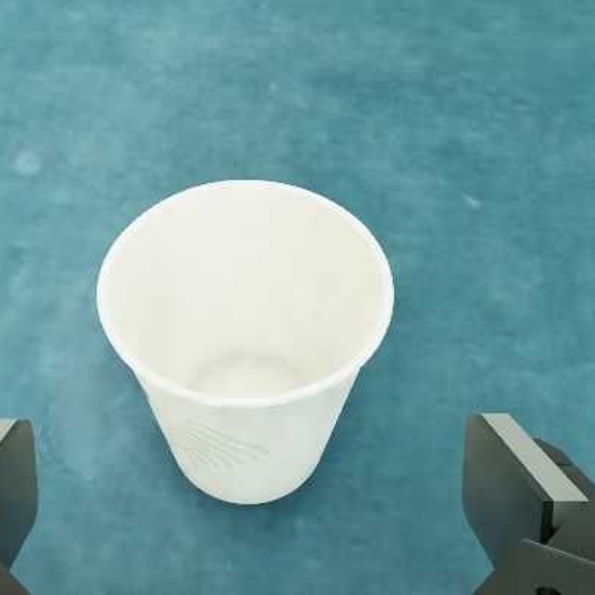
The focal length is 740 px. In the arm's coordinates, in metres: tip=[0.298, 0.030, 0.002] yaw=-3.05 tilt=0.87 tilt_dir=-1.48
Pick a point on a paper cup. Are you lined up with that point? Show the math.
Paper cup: at (204, 344)
Where the gripper would land, going straight down: (250, 579)
Gap right in the image ≈ -0.014 m
Gap up in the image ≈ 0.075 m
Image right, in the arm's axes = (cos(yaw), sin(yaw)) = (cos(-3.05), sin(-3.05)) = (-0.996, -0.091)
Image up, in the arm's axes = (-sin(yaw), cos(yaw)) = (0.091, -0.996)
Move = gap right × image right + gap up × image up = -0.014 × (-0.996, -0.091) + 0.075 × (0.091, -0.996) = (0.021, -0.073) m
New position = tip + move = (0.298, 0.030) + (0.021, -0.073) = (0.319, -0.043) m
Distance to move = √(0.021² + (-0.073)²) = 0.076 m
Lined up (within 0.02 m)? 0.076 ≥ 0.02, so no
